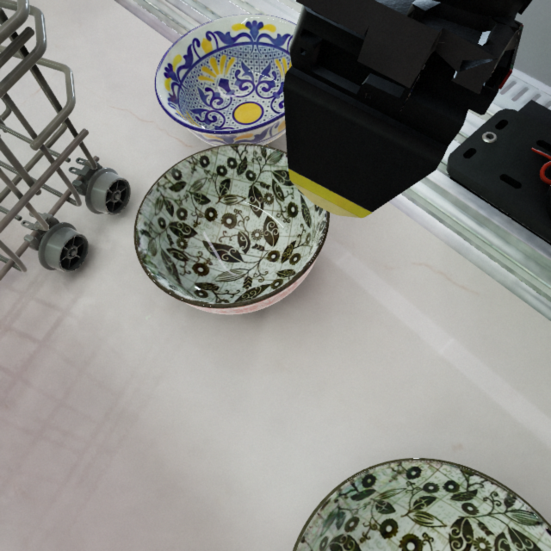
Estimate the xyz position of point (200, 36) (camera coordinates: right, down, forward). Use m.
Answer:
(-0.059, -0.186, 0.416)

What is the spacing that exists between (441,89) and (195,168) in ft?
0.68

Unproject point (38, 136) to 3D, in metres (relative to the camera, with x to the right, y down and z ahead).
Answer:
(-0.138, -0.081, 0.312)

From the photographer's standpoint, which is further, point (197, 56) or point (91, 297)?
point (197, 56)

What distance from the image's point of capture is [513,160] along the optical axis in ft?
1.21

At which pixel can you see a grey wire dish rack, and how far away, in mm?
[52,234], 362 mm

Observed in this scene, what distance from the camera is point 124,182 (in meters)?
0.40

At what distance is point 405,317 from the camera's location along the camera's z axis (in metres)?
0.34

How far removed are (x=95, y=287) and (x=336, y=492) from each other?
233 mm

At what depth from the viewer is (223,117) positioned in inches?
16.83

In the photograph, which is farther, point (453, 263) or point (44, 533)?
point (453, 263)

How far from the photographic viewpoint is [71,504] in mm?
309

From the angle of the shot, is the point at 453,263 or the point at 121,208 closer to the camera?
the point at 453,263

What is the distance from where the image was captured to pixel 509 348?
0.32 m

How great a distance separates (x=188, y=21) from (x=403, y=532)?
0.48m

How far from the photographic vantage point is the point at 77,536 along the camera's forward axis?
0.985 feet

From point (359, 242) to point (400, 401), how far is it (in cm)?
11.3

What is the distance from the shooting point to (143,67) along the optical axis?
0.49 m
